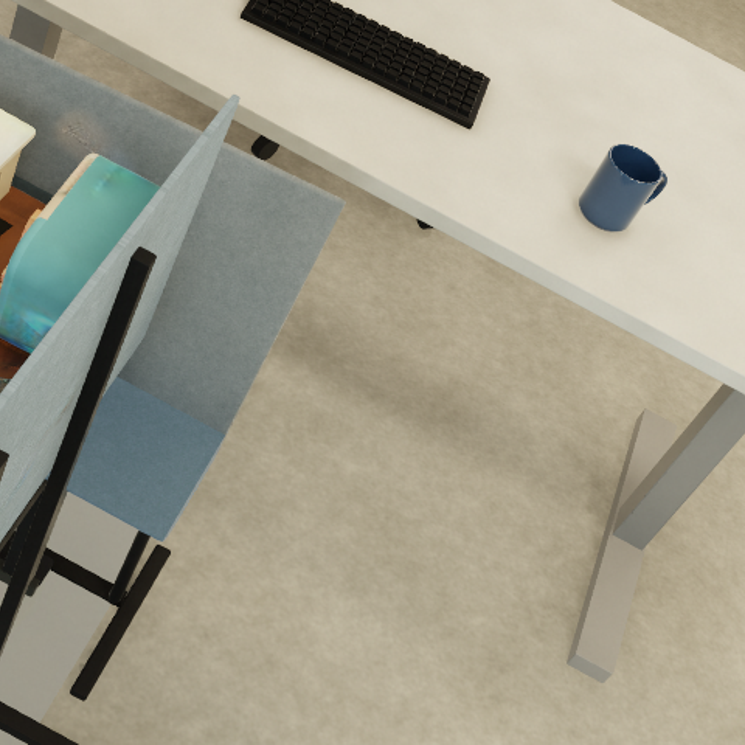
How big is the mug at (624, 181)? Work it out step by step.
Real span ≈ 12.1 cm
Opposite edges: (588, 221), (649, 155)
Apparent span = √((649 - 588)² + (221 - 155)²) = 90 px
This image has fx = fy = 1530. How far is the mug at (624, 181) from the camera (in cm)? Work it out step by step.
Distance from the camera = focal length × real span / apparent span = 1530 × 12.1 / 90 = 205.7 cm
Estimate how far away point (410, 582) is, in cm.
252.5
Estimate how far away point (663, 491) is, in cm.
260.3
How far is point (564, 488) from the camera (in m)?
2.794
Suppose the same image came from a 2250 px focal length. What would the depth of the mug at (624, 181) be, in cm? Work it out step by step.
Distance from the camera = focal length × real span / apparent span = 2250 × 12.1 / 90 = 302.5 cm
